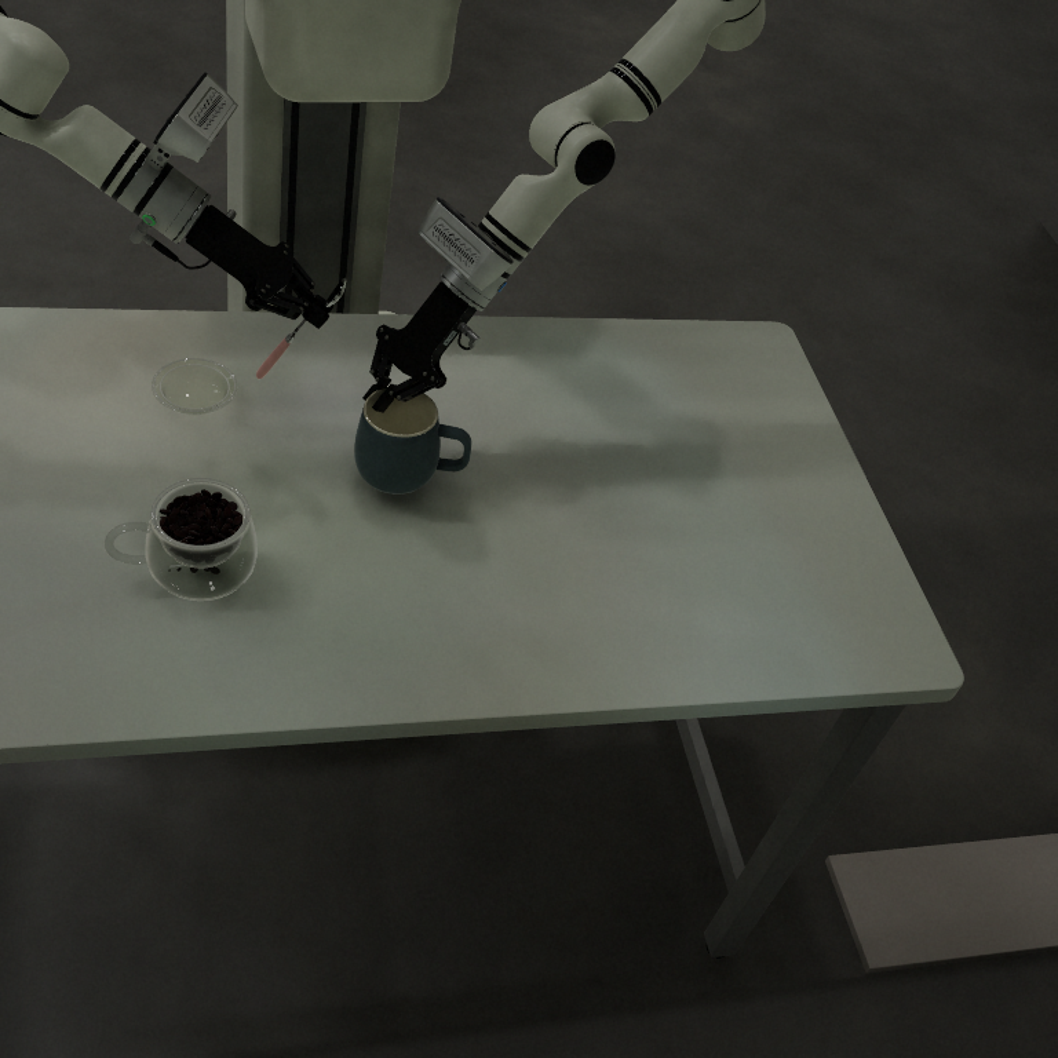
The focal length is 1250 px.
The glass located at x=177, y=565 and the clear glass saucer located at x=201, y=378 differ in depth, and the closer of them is the glass.
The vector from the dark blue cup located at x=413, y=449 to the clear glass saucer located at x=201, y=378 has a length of 0.30 metres.
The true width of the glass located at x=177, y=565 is 0.11 metres.
